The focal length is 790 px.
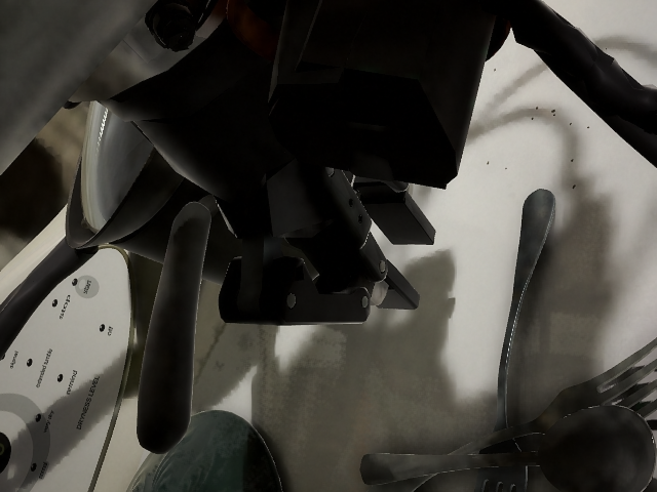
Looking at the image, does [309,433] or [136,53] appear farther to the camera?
[309,433]

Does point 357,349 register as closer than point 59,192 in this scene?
Yes

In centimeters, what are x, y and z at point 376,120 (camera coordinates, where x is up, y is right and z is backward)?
(2.5, 0.9, -15.5)

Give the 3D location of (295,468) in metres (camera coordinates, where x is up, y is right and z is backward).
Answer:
(-0.126, -0.019, -0.443)

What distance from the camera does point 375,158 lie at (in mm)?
164

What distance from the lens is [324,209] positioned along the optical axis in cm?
27.9

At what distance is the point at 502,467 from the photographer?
32.5 centimetres

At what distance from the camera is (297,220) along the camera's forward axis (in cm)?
26.5

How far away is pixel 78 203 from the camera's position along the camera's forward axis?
521mm

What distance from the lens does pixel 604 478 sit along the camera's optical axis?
0.938ft

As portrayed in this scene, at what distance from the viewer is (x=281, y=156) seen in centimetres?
23.7

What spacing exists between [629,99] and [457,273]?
0.255m

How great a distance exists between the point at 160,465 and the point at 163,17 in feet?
1.352

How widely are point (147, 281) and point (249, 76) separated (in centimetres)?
43.7

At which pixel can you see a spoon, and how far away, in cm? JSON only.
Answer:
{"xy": [613, 444], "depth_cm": 28.5}

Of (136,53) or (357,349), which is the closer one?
(136,53)

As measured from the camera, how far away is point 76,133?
3.109 ft

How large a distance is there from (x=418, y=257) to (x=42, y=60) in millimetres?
350
